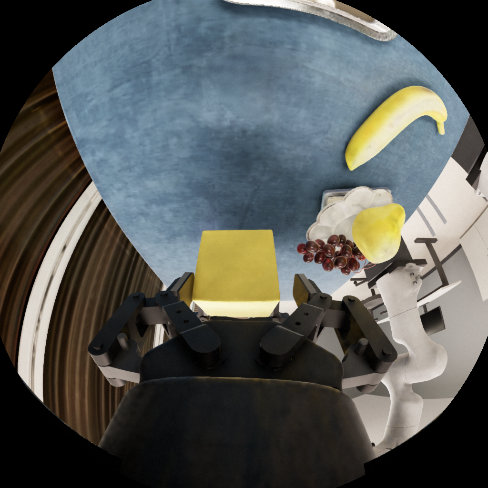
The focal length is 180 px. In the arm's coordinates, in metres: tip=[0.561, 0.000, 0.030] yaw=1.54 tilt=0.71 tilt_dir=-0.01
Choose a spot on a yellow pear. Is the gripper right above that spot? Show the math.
Yellow pear: pixel (382, 224)
Going straight down, the gripper lands at: (244, 236)
Error right in the picture ~ 0.162 m
Error up in the picture ~ 0.022 m
Picture right, in the arm's axes = (cos(yaw), sin(yaw)) = (cos(1.54), sin(1.54)) = (0.031, 1.000)
Picture up, in the arm's axes = (-sin(yaw), cos(yaw)) = (-1.000, 0.031)
Move = error right * picture right + error up * picture up = 0.162 * (0.031, 1.000) + 0.022 * (-1.000, 0.031) = (-0.017, 0.163) m
New position = tip + move = (0.561, 0.000) + (-0.017, 0.163) = (0.544, 0.163) m
Distance to move = sqrt((-0.017)**2 + 0.163**2) = 0.164 m
Lined up (within 0.02 m)? 0.164 >= 0.02, so no
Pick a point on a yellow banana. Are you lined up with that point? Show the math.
Yellow banana: pixel (364, 139)
Going straight down, the gripper lands at: (244, 236)
Error right in the picture ~ 0.131 m
Error up in the picture ~ 0.095 m
Picture right, in the arm's axes = (cos(yaw), sin(yaw)) = (cos(1.54), sin(1.54)) = (0.031, 1.000)
Picture up, in the arm's axes = (-sin(yaw), cos(yaw)) = (-1.000, 0.031)
Move = error right * picture right + error up * picture up = 0.131 * (0.031, 1.000) + 0.095 * (-1.000, 0.031) = (-0.091, 0.134) m
New position = tip + move = (0.561, 0.000) + (-0.091, 0.134) = (0.470, 0.134) m
Distance to move = sqrt((-0.091)**2 + 0.134**2) = 0.162 m
Lined up (within 0.02 m)? 0.162 >= 0.02, so no
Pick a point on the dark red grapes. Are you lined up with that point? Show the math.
Dark red grapes: pixel (350, 260)
Going straight down, the gripper lands at: (244, 236)
Error right in the picture ~ 0.171 m
Error up in the picture ~ -0.079 m
Picture right, in the arm's axes = (cos(yaw), sin(yaw)) = (cos(1.54), sin(1.54)) = (0.031, 1.000)
Picture up, in the arm's axes = (-sin(yaw), cos(yaw)) = (-1.000, 0.031)
Move = error right * picture right + error up * picture up = 0.171 * (0.031, 1.000) + (-0.079) * (-1.000, 0.031) = (0.084, 0.169) m
New position = tip + move = (0.561, 0.000) + (0.084, 0.169) = (0.645, 0.169) m
Distance to move = sqrt(0.084**2 + 0.169**2) = 0.189 m
Lined up (within 0.02 m)? 0.189 >= 0.02, so no
